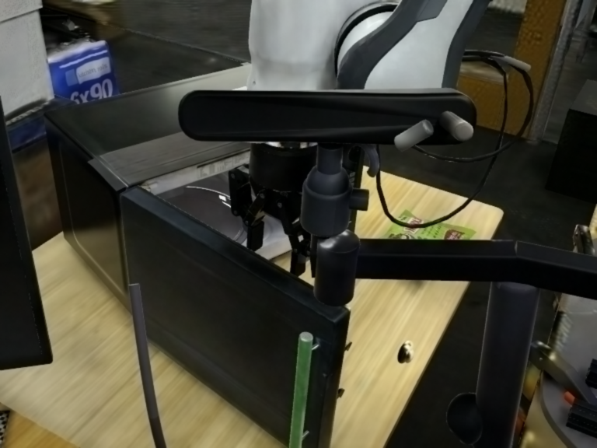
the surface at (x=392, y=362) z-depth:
39.6 inches
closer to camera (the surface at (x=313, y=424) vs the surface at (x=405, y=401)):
the surface at (x=313, y=424)
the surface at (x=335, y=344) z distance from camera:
28.4 inches
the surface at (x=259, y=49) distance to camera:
24.7 inches
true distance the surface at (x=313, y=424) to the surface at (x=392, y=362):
9.7 inches
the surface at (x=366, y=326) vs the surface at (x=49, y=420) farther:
the surface at (x=366, y=326)
